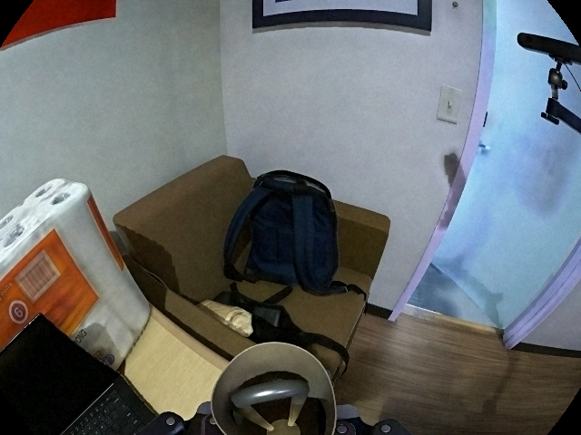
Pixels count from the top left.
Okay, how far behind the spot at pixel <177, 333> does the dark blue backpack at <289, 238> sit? 435 mm
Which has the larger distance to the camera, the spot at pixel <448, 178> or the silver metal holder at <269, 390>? the spot at pixel <448, 178>
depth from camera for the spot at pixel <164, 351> 345 mm
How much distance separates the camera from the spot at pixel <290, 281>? 845 mm
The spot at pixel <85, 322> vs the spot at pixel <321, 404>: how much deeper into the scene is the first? 154 mm
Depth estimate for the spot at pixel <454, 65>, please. 473 mm
